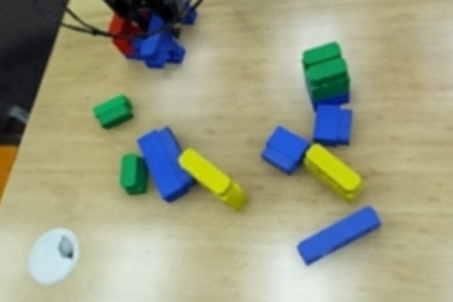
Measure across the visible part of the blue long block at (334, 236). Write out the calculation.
Physical size ≈ 12.5 cm
Edges: (300, 255), (377, 214)
Apparent size = sqrt((377 - 300)^2 + (255 - 214)^2) = 87 px
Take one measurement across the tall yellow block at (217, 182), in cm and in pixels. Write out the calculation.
Physical size ≈ 12.9 cm
Edges: (182, 154), (244, 204)
Apparent size = sqrt((244 - 182)^2 + (204 - 154)^2) = 80 px
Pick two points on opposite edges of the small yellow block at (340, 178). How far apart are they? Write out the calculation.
Physical size ≈ 10.4 cm
Edges: (307, 151), (359, 194)
Apparent size = sqrt((359 - 307)^2 + (194 - 151)^2) = 67 px
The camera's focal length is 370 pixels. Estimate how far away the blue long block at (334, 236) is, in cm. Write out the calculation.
Distance = focal length * physical size / apparent size = 370 * 12.5 / 87 = 53.2 cm
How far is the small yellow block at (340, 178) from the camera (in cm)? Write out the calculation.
Distance = focal length * physical size / apparent size = 370 * 10.4 / 67 = 57.4 cm
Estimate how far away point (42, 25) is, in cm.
199.9
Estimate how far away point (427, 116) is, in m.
0.615
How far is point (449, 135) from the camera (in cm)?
59.7
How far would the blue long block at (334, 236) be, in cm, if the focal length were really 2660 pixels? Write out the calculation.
Distance = focal length * physical size / apparent size = 2660 * 12.5 / 87 = 382.2 cm
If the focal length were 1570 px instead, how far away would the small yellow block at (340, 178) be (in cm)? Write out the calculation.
Distance = focal length * physical size / apparent size = 1570 * 10.4 / 67 = 243.7 cm
